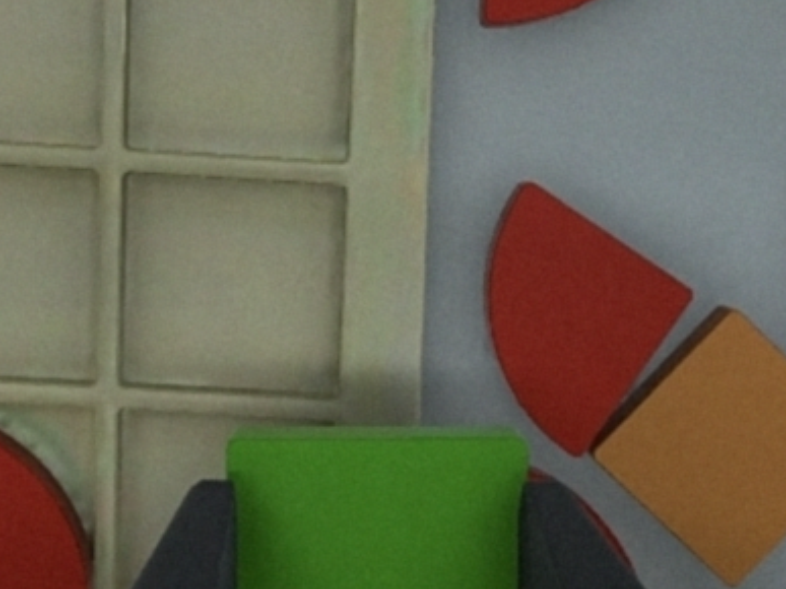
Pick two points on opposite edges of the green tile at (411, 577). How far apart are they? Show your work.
True size ≈ 2.3 cm
Edge pixels: (237, 577), (517, 577)
Size in pixels = 517 - 237 = 280 px
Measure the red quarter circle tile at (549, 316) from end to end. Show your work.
True size ≈ 2.2 cm
Edge pixels: (483, 271), (637, 376)
Size in pixels = √((637 - 483)² + (376 - 271)²) = 186 px
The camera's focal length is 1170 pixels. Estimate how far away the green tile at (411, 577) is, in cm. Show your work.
Depth = focal length · true size / size in pixels = 1170 · 2.3 / 280 = 9.6 cm
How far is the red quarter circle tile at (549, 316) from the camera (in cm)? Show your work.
Depth = focal length · true size / size in pixels = 1170 · 2.2 / 186 = 13.8 cm
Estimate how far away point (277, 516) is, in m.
0.096
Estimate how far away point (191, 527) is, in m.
0.085
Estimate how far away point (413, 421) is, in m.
0.140
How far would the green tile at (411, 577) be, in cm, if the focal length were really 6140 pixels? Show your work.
Depth = focal length · true size / size in pixels = 6140 · 2.3 / 280 = 50.4 cm
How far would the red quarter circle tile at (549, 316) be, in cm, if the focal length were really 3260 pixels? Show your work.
Depth = focal length · true size / size in pixels = 3260 · 2.2 / 186 = 38.6 cm
